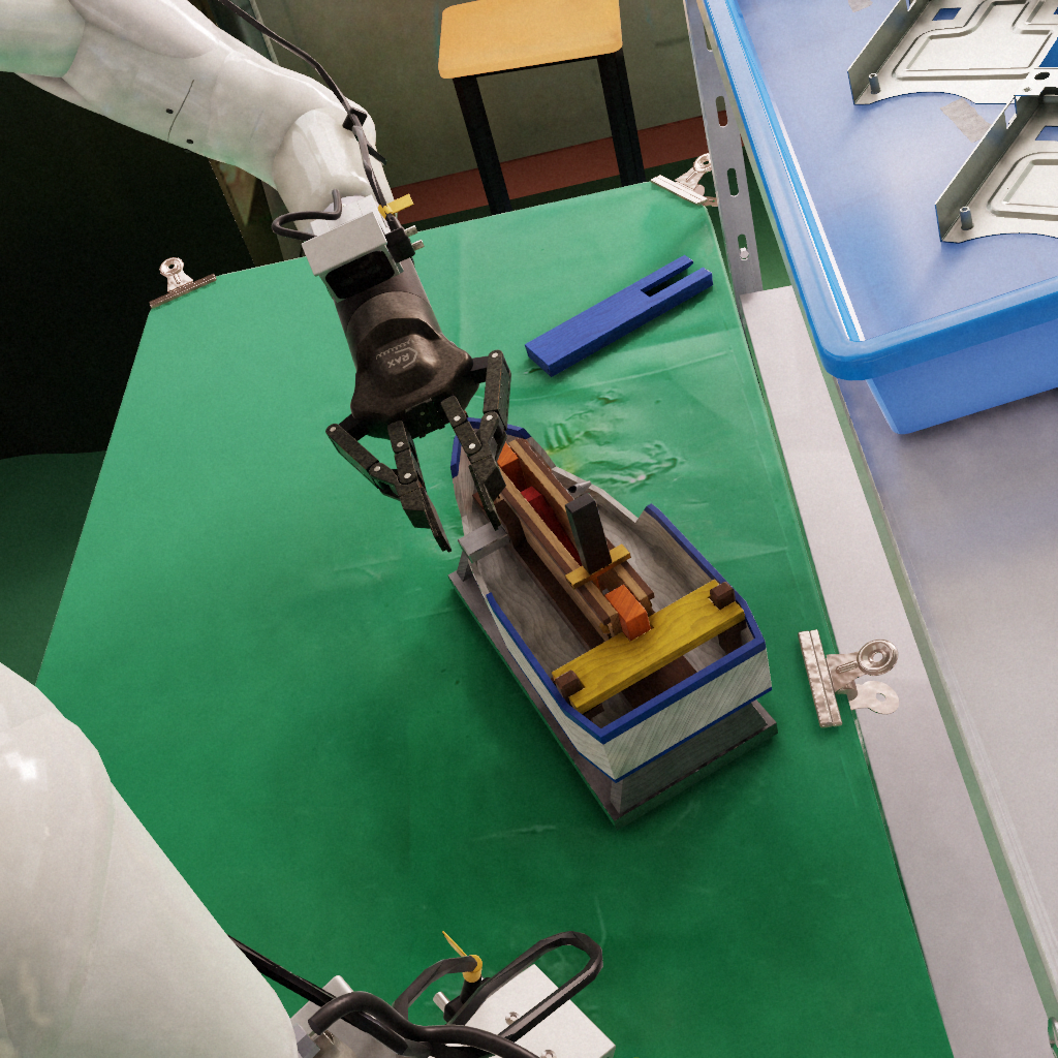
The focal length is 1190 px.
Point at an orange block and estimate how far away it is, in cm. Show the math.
Pixel: (632, 617)
Edge pixels: (616, 589), (642, 634)
Size in the image = sqrt((642 - 616)^2 + (634 - 589)^2) = 52 px
Actual size ≈ 3.0 cm
Distance = focal length * actual size / size in the image = 1190 * 3.0 / 52 = 68.7 cm
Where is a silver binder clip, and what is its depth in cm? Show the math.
Pixel: (831, 672)
Edge pixels: (809, 681), (896, 660)
Size in the image = sqrt((896 - 809)^2 + (681 - 660)^2) = 89 px
Actual size ≈ 5.7 cm
Distance = focal length * actual size / size in the image = 1190 * 5.7 / 89 = 76.2 cm
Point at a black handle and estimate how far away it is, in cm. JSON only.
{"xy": [582, 518], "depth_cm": 67.0}
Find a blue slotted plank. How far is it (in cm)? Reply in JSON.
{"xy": [602, 315], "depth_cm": 107.6}
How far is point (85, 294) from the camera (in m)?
2.124
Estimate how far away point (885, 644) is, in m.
0.764
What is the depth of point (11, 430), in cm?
237.5
